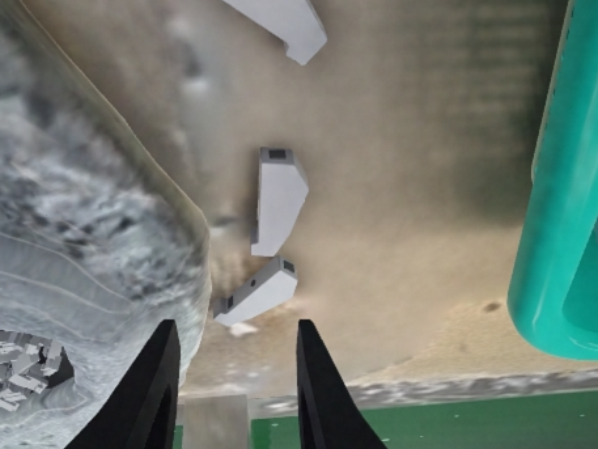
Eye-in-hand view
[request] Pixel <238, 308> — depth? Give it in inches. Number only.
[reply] 7.4
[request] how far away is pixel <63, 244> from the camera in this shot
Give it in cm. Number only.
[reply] 12.1
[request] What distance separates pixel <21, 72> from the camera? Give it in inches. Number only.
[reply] 3.9
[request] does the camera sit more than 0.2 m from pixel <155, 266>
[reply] No.
